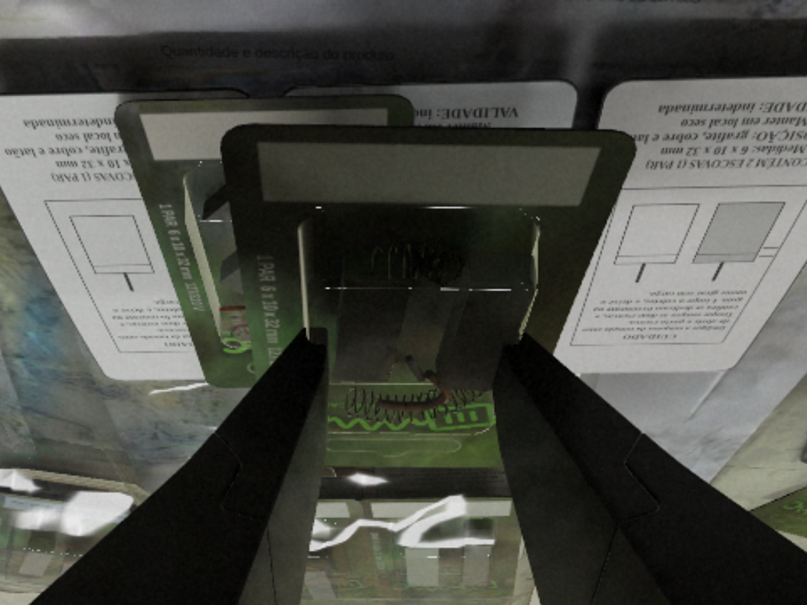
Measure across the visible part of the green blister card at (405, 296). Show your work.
Physical span ~ 5.5 cm
Endpoints: (243, 294), (576, 299)
Span in the image = sqrt((576 - 243)**2 + (299 - 294)**2) = 333 px
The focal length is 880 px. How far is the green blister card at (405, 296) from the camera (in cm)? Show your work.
Depth = focal length * physical span / span in the image = 880 * 5.5 / 333 = 14.5 cm
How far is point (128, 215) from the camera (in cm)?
18.6
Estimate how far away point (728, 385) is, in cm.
27.2
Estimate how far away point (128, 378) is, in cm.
24.6
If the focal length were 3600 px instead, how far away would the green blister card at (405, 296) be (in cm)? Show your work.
Depth = focal length * physical span / span in the image = 3600 * 5.5 / 333 = 59.5 cm
